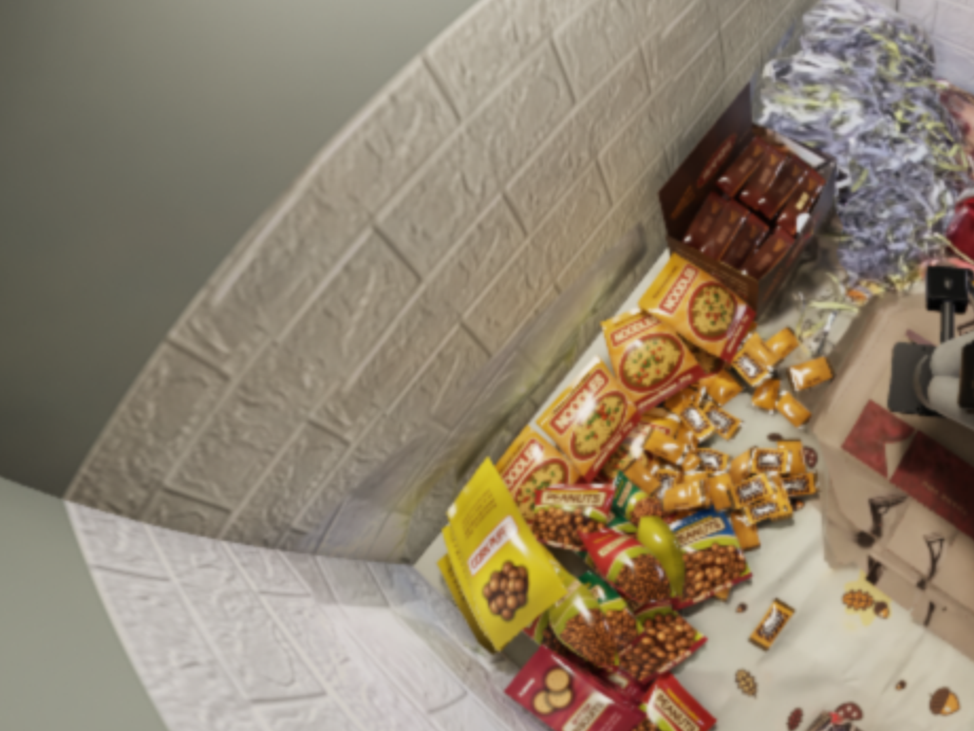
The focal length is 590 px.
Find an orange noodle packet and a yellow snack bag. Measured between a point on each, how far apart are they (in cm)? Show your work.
Orange noodle packet: pixel (715, 313), depth ≈ 65.2 cm
Yellow snack bag: pixel (493, 537), depth ≈ 57.0 cm
Gap across the image ≈ 34.0 cm
Depth gap = 65.2 - 57.0 = 8.2 cm
Total distance = √(gap across the image² + depth gap²) = √(34.0² + 8.2²) = 35.0 cm
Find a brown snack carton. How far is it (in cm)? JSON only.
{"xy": [696, 172], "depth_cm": 65.1}
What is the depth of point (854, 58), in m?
0.679
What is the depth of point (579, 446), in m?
0.633
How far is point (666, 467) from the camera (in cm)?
63.8
